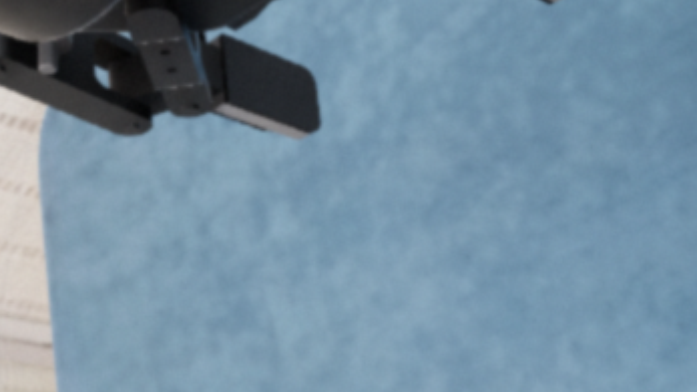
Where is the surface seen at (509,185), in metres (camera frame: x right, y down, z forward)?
(0.089, -0.006, 0.683)

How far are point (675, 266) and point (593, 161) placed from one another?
0.08 meters

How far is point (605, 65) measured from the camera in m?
0.66

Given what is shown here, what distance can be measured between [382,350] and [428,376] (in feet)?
0.13

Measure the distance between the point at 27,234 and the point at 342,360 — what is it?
0.51 m

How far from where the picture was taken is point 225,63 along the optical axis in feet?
1.14

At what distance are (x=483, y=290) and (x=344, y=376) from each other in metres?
0.11

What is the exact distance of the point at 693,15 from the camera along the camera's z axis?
0.62 m

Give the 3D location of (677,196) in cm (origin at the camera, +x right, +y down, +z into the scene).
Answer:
(16.2, 0.0, 60.6)

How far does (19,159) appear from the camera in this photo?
109.3 cm

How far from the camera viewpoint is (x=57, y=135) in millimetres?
1036

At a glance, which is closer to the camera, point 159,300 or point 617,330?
point 617,330

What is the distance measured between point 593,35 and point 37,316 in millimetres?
748

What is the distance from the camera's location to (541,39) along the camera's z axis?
2.265 feet

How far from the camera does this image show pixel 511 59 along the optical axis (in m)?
0.70

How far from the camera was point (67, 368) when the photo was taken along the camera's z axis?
943 mm

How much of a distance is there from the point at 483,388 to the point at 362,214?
14.7cm

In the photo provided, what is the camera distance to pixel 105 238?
950mm

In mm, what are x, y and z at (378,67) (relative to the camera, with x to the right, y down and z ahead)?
(19, -81, 779)
